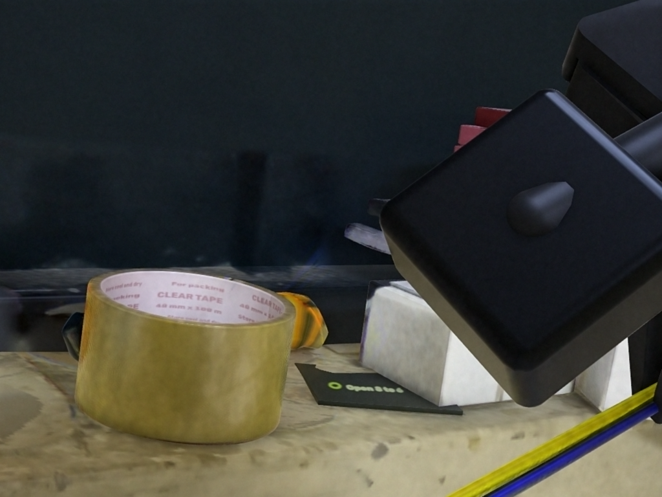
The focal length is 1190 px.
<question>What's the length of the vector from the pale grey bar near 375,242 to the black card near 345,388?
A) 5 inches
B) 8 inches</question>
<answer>A) 5 inches</answer>
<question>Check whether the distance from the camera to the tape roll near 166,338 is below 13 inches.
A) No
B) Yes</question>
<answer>A) No</answer>
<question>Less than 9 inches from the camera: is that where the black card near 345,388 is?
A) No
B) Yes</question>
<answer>A) No</answer>
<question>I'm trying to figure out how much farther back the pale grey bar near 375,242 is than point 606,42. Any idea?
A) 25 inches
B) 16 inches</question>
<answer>B) 16 inches</answer>
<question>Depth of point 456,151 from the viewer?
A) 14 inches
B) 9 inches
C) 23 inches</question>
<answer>B) 9 inches</answer>
